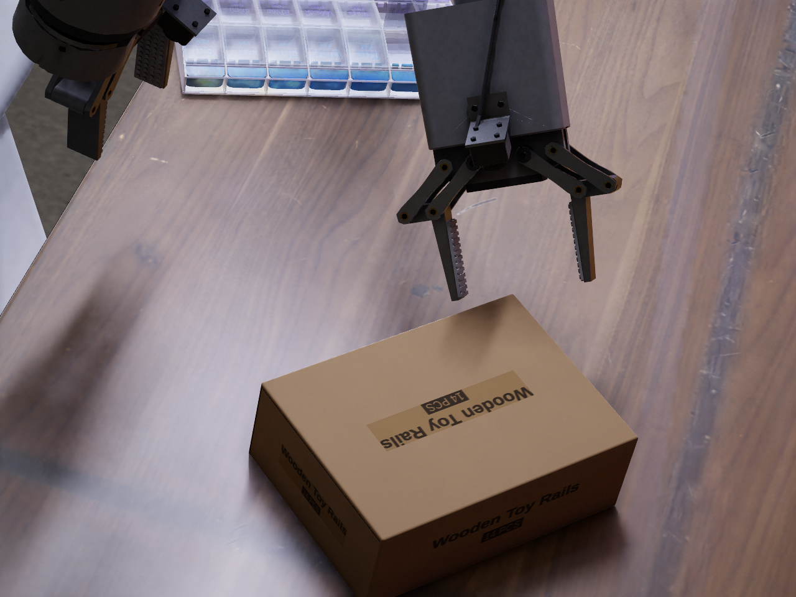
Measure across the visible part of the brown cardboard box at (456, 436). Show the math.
Physical span ~ 21.7 cm
Edge pixels: (288, 506), (589, 381)
Apparent span = sqrt((589 - 288)**2 + (506 - 381)**2) = 326 px
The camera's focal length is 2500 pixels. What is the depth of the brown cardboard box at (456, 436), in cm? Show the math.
Depth = focal length * physical span / apparent span = 2500 * 21.7 / 326 = 166.4 cm
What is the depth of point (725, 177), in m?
1.943
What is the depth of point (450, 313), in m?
1.785
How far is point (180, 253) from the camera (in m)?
1.783
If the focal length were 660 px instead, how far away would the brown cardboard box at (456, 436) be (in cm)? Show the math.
Depth = focal length * physical span / apparent span = 660 * 21.7 / 326 = 43.9 cm
